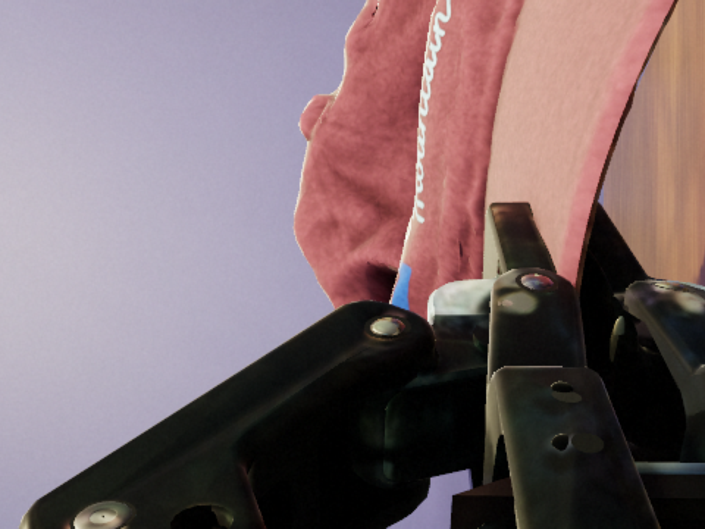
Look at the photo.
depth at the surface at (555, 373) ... 10.3 cm
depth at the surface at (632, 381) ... 12.9 cm
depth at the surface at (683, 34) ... 46.5 cm
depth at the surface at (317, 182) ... 31.4 cm
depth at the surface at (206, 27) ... 84.1 cm
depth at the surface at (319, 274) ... 30.3 cm
